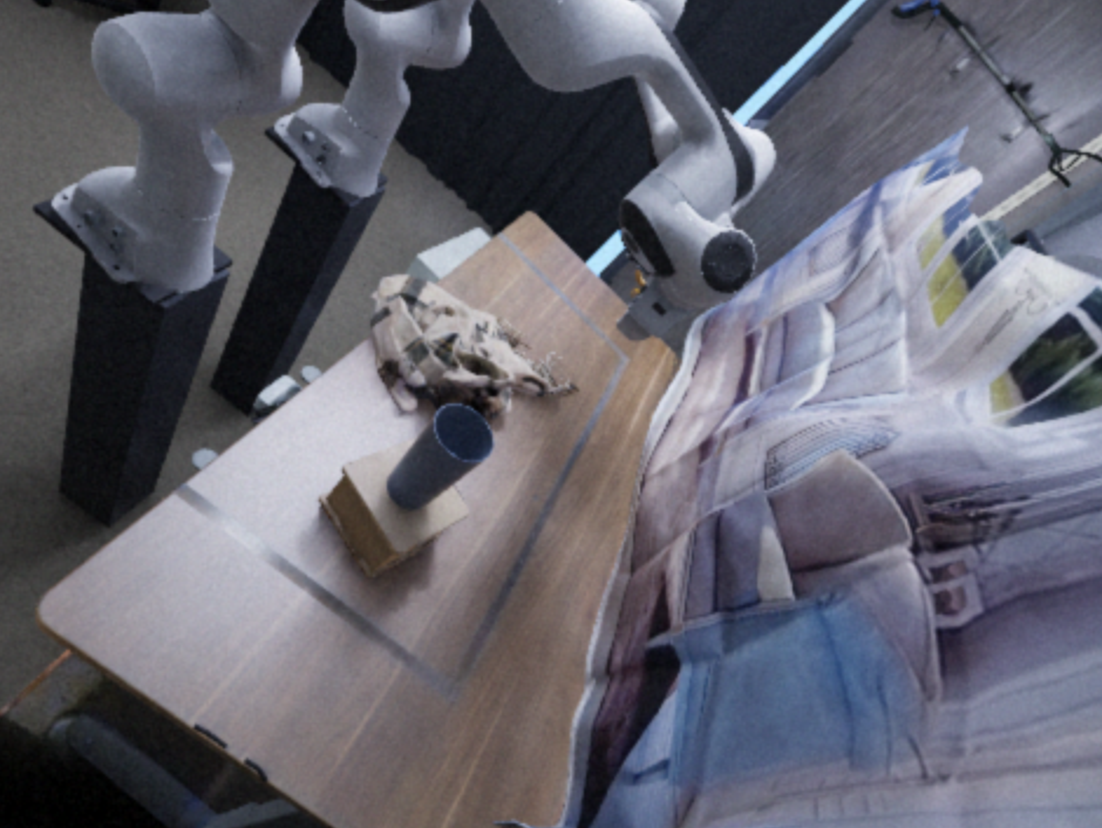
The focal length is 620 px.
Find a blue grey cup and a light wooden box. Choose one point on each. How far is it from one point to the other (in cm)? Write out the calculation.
Blue grey cup: at (470, 442), depth ≈ 86.0 cm
Light wooden box: at (371, 510), depth ≈ 86.6 cm
Gap across the image ≈ 16.8 cm
Depth gap = 86.6 − 86.0 = 0.6 cm
Straight-line distance = √(gap across the image² + depth gap²) = √(16.8² + 0.6²) = 16.8 cm
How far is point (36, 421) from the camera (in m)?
1.556
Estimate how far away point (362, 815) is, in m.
0.782
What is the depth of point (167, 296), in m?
0.955
